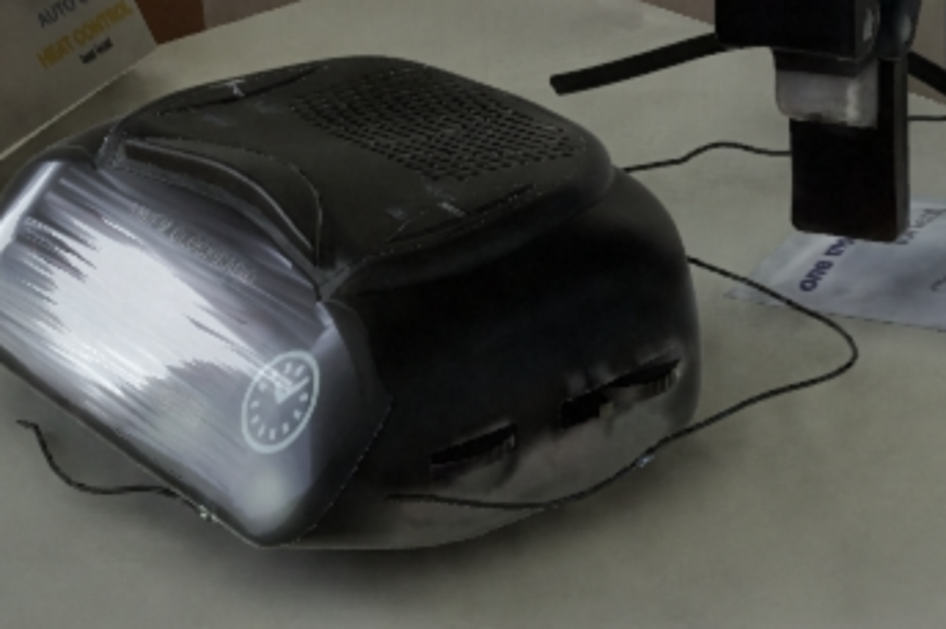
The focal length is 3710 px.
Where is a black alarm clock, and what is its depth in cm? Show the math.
Pixel: (320, 284)
Edge pixels: (16, 377), (681, 238)
Span in pixels = √((681 - 16)² + (377 - 238)²) = 679 px
True span ≈ 12.7 cm
Depth = focal length · true span / span in pixels = 3710 · 12.7 / 679 = 69.4 cm
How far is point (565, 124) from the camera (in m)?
0.702
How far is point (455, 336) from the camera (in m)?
0.633
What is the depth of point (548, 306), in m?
0.643
